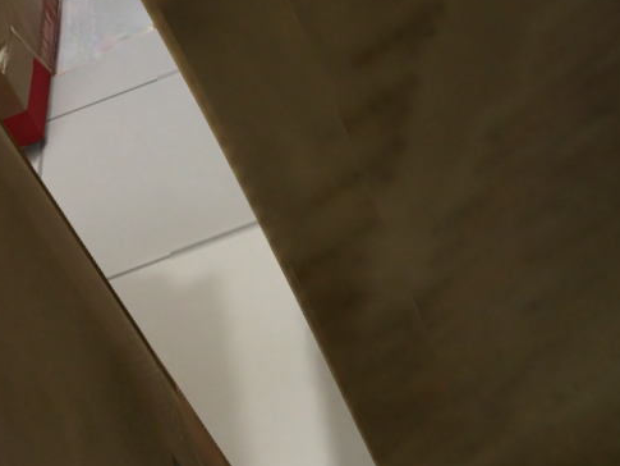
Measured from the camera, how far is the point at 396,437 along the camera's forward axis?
1.932 ft

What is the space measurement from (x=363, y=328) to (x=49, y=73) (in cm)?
78.6

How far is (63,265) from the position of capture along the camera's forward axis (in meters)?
0.434

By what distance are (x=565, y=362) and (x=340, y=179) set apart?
0.547 feet

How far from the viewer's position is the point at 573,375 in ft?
1.882

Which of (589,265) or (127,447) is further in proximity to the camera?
(589,265)

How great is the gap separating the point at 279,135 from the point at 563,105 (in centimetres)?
12.0

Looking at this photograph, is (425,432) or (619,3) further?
(425,432)

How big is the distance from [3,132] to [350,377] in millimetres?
215

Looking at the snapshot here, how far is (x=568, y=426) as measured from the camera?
59.7 centimetres

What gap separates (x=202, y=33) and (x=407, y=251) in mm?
142

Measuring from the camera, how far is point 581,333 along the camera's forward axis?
556 mm

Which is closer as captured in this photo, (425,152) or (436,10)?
(436,10)

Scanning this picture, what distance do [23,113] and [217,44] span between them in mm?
715

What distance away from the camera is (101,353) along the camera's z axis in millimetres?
433

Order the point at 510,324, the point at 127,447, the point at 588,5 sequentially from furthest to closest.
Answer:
the point at 510,324
the point at 588,5
the point at 127,447

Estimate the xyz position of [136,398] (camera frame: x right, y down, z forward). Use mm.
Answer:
(-68, 65, 454)

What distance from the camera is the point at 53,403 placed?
1.173 feet

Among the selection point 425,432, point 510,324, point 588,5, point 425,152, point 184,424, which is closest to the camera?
point 588,5

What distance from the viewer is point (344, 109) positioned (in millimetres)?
464

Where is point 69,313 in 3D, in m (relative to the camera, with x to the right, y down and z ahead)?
(-0.086, 0.029, 0.416)

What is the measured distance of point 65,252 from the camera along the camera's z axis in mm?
444

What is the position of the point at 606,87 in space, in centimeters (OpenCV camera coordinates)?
(12.4, -6.1, 46.9)
